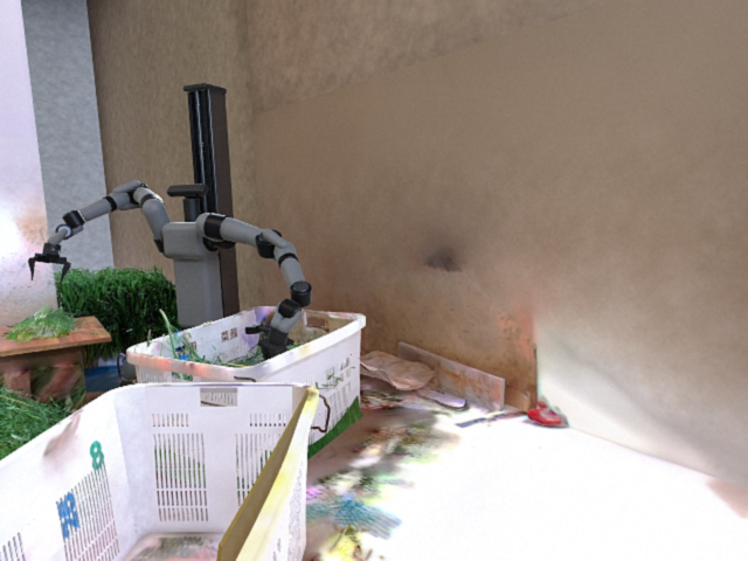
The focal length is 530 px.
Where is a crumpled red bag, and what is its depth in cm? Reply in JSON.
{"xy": [551, 418], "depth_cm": 178.0}
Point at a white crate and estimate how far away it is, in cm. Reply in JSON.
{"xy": [112, 421], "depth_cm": 116.3}
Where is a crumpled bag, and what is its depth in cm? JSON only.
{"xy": [401, 375], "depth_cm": 218.6}
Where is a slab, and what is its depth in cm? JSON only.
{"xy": [493, 390], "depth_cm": 192.3}
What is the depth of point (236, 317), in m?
1.913
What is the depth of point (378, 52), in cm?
229.2
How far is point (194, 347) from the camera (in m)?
1.737
